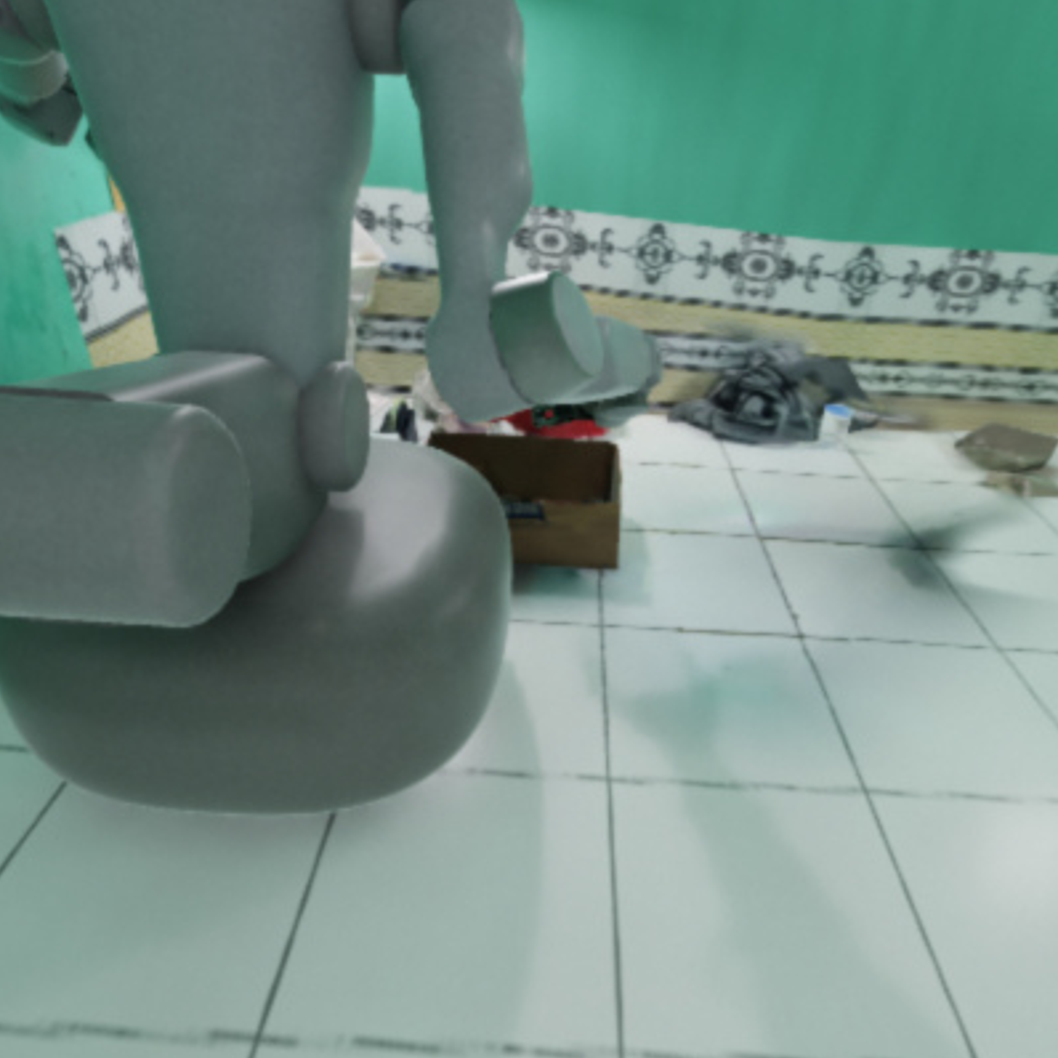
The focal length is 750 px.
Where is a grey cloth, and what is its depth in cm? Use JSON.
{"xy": [761, 418], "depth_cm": 183.0}
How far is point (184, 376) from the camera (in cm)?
58.2
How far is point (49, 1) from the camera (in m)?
0.61
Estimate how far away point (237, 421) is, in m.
0.62
